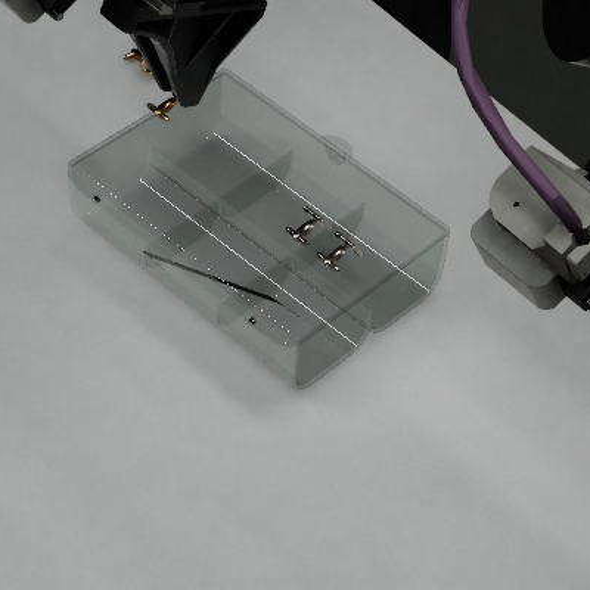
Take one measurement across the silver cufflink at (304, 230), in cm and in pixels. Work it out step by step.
Actual size: about 1.9 cm
Edges: (295, 240), (320, 215)
Size in the image = sqrt((320 - 295)^2 + (240 - 215)^2) = 35 px
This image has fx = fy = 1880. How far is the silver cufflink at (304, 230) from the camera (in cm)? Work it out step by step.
Depth = focal length * actual size / size in the image = 1880 * 1.9 / 35 = 102.1 cm
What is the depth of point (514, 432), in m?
1.009
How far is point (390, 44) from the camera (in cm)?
121.5
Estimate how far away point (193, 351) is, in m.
1.025
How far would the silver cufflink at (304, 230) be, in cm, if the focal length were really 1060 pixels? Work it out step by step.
Depth = focal length * actual size / size in the image = 1060 * 1.9 / 35 = 57.5 cm
